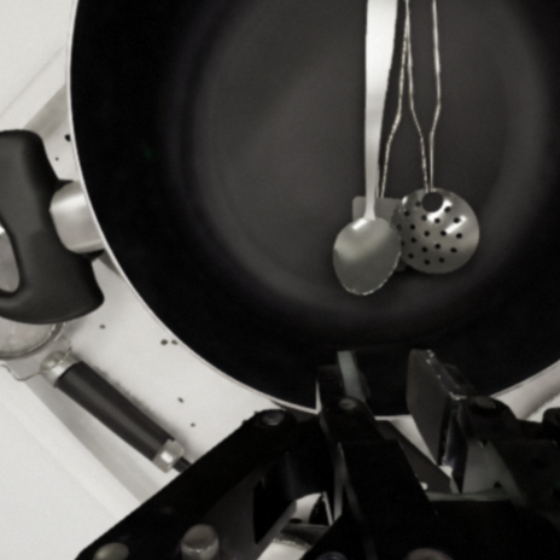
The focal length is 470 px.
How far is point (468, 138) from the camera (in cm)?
27.1
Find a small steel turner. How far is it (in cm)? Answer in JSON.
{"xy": [385, 210], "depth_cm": 28.4}
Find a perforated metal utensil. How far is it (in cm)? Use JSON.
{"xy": [464, 211], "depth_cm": 28.1}
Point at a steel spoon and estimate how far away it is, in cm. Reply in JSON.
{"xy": [363, 260], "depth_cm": 28.0}
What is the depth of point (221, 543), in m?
0.09
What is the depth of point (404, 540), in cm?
6.8
